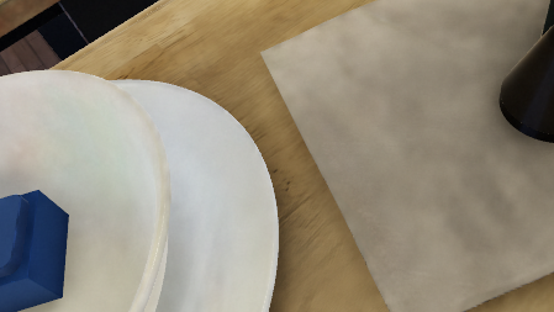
Input: Give me the range from the camera to the point at 499,107. In millimetres, please. Use a full sentence.
Output: The camera sees the point at 499,107 at a depth of 172 mm.
Input: Give me the range from the camera to the point at 283,125. In millimetres, please. Use a full sentence.
Output: The camera sees the point at 283,125 at a depth of 196 mm.
Input: Give me the range from the camera to the point at 179,70. In millimetres, please. Use a full sentence.
Output: The camera sees the point at 179,70 at a depth of 233 mm.
Input: Give me the range from the camera to the point at 318,170. In millimetres, please. Use a full sentence.
Output: The camera sees the point at 318,170 at a depth of 178 mm.
Input: Give me the range from the camera to the point at 140,32. In millimetres, please. Use a full sentence.
Output: The camera sees the point at 140,32 at a depth of 261 mm.
Input: Give me the range from the camera to the point at 219,164. In millimetres, please. Use a full sentence.
Output: The camera sees the point at 219,164 at a depth of 171 mm.
Input: How far is the point at 179,70 located from the point at 318,170? In millimetres, please. Use a full sentence.
Output: In the real scene, the point at 179,70 and the point at 318,170 are separated by 95 mm, point to point.
Input: What is the depth value of the point at 506,167? In millimetres, please. Use a full sentence.
Output: The depth of the point at 506,167 is 157 mm.
